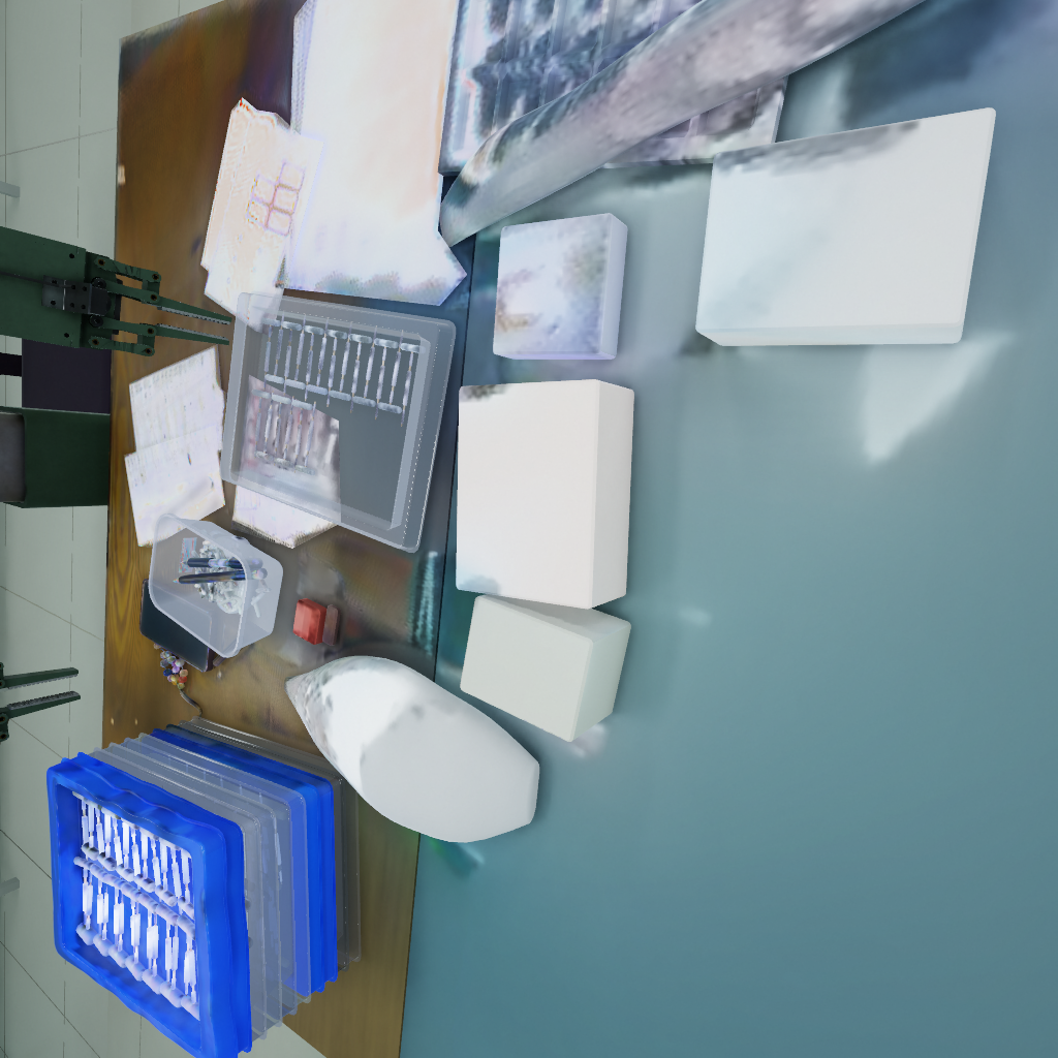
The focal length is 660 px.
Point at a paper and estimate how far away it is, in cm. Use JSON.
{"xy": [236, 260], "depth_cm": 78.5}
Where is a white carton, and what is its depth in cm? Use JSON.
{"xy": [522, 504], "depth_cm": 52.2}
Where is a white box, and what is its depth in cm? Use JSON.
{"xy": [868, 243], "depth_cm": 39.2}
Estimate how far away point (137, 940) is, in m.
0.693
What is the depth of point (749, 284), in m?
0.429
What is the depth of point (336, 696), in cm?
67.1
